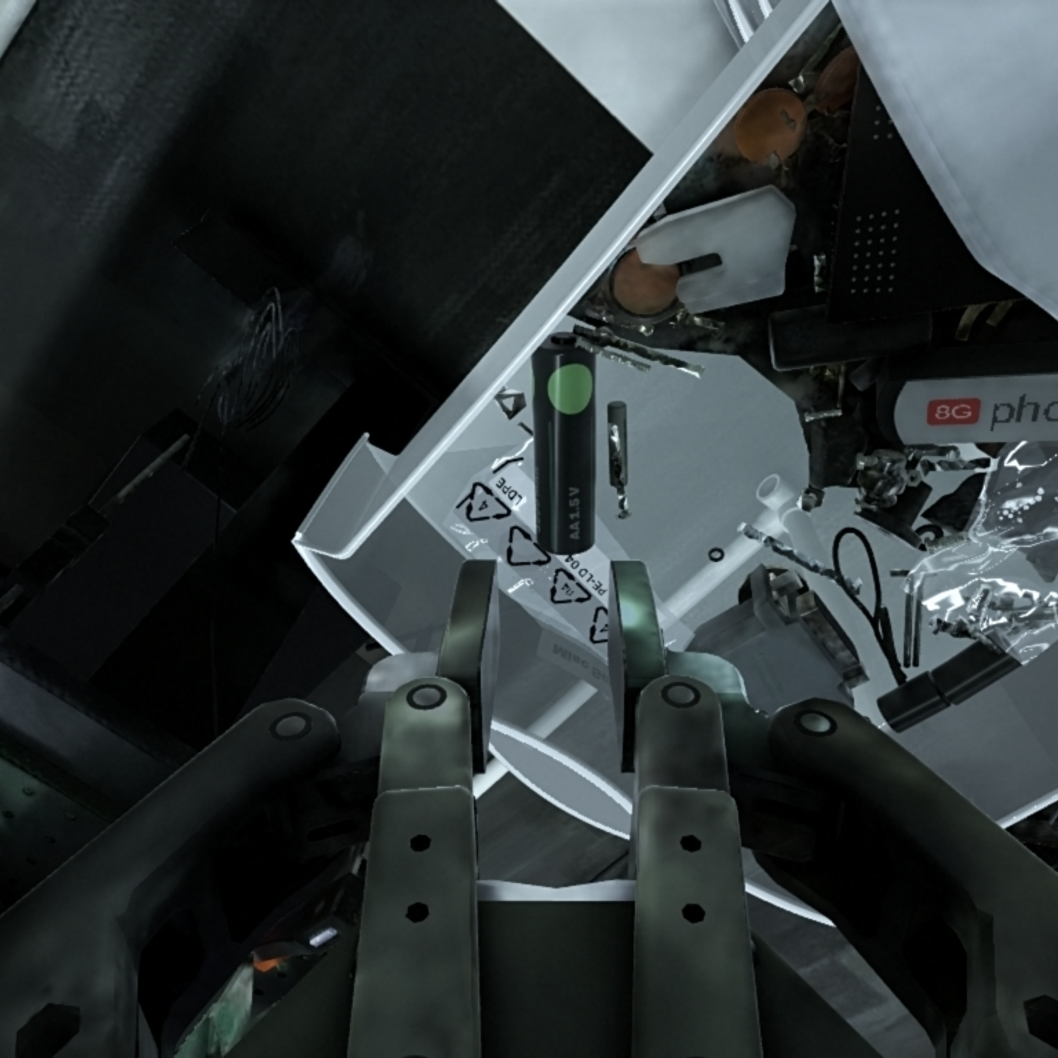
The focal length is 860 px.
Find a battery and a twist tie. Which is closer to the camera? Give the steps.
Battery: at (564, 471), depth: about 19.1 cm
Twist tie: at (878, 616), depth: about 21.2 cm
Comparison: 19.1 < 21.2
Closer: battery
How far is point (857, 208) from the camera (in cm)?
15.4
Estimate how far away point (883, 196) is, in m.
0.153
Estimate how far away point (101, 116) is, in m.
1.036
